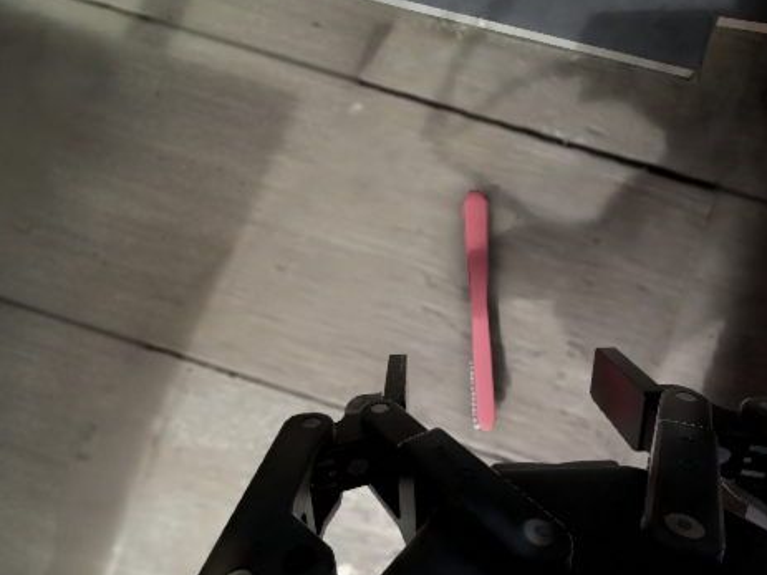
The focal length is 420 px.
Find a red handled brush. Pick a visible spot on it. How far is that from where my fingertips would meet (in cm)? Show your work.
Where the fingertips would meet: at (497, 365), depth: about 17.2 cm
Red handled brush: at (481, 415), depth: about 21.3 cm
Forward = object depth - fingertip depth = 21.3 - 17.2 = 4.1 cm
Right of the fingertips: about 0.1 cm
Down from the fingertips: about 2.8 cm
Straight-line distance = sqrt(forward^2 + right^2 + down^2) = sqrt(4.1^2 + 0.1^2 + 2.8^2) = 5.0 cm
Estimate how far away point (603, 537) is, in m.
0.08
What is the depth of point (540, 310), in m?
0.24
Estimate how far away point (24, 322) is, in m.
0.25
